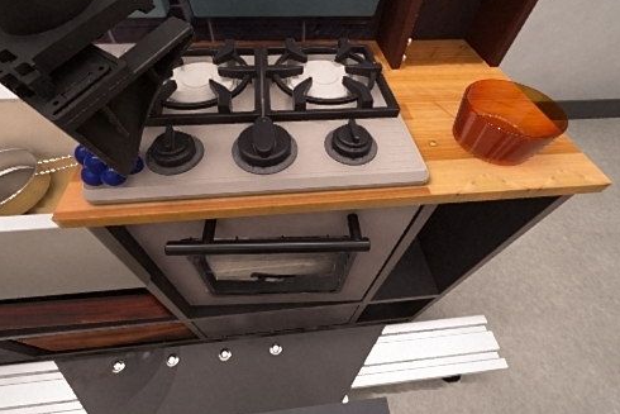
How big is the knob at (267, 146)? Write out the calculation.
Actual span ≈ 5.6 cm
Edges: (244, 170), (285, 129)
Span in pixels = √((285 - 244)² + (170 - 129)²) = 58 px
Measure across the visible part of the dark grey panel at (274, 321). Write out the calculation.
Actual span ≈ 31.3 cm
Edges: (201, 329), (352, 314)
Span in pixels = √((352 - 201)² + (329 - 314)²) = 152 px
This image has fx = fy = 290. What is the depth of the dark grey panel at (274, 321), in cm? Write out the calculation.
Depth = focal length · actual span / span in pixels = 290 · 31.3 / 152 = 59.7 cm
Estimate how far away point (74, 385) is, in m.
0.51
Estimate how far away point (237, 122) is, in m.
0.30
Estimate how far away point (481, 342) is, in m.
0.57
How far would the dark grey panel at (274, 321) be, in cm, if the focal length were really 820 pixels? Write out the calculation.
Depth = focal length · actual span / span in pixels = 820 · 31.3 / 152 = 168.9 cm
